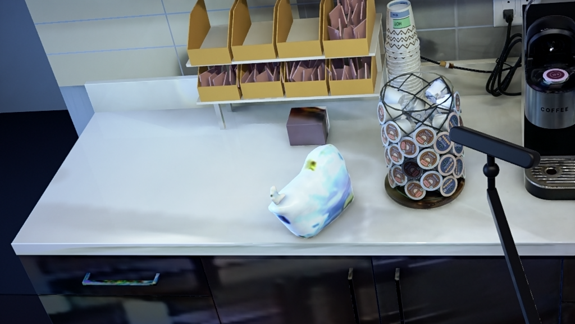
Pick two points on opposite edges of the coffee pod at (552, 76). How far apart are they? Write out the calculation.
True size: about 5.0 cm
Opposite edges: (543, 76), (567, 76)
Size in pixels = 567 - 543 = 24 px
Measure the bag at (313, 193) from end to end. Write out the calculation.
True size: about 21.0 cm
Opposite edges: (281, 222), (345, 166)
Size in pixels = sqrt((345 - 281)^2 + (222 - 166)^2) = 85 px
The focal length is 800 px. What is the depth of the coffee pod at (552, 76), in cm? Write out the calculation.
Distance from the camera = focal length * true size / size in pixels = 800 * 5.0 / 24 = 166.7 cm
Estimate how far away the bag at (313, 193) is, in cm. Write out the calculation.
Distance from the camera = focal length * true size / size in pixels = 800 * 21.0 / 85 = 197.6 cm
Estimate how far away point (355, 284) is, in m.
1.95
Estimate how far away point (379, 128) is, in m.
2.19
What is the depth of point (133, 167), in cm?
224.0
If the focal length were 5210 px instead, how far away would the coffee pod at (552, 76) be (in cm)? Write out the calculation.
Distance from the camera = focal length * true size / size in pixels = 5210 * 5.0 / 24 = 1085.4 cm
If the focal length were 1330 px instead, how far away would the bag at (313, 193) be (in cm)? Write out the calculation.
Distance from the camera = focal length * true size / size in pixels = 1330 * 21.0 / 85 = 328.6 cm
